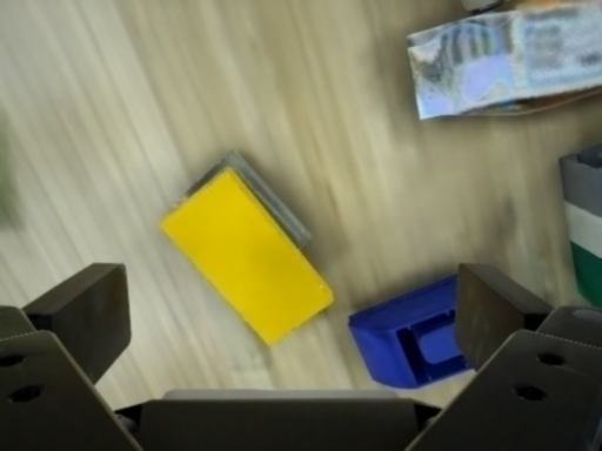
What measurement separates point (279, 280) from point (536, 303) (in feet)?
0.34

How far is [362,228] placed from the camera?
20.3 cm

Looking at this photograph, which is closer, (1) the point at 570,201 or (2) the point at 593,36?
(2) the point at 593,36

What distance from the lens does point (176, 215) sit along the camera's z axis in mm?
169

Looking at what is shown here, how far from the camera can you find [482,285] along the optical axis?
0.338 feet

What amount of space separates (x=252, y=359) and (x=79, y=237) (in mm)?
94

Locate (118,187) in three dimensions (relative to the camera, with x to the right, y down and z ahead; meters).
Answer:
(-0.075, -0.016, 0.194)

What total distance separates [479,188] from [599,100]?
2.23 inches

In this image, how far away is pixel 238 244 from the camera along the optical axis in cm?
17.3

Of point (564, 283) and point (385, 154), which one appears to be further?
point (564, 283)

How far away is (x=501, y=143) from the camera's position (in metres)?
0.19

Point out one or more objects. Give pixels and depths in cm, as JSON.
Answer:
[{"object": "yellow toy brick", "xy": [228, 250], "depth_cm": 17.3}]

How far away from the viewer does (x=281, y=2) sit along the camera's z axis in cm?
17.4

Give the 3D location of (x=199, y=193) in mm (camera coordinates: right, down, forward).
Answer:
(-36, -11, 167)

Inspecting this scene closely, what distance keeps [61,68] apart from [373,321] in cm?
15.7

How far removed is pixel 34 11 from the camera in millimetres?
173

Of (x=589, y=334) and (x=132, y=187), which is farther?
(x=132, y=187)

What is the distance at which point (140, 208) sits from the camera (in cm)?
19.7
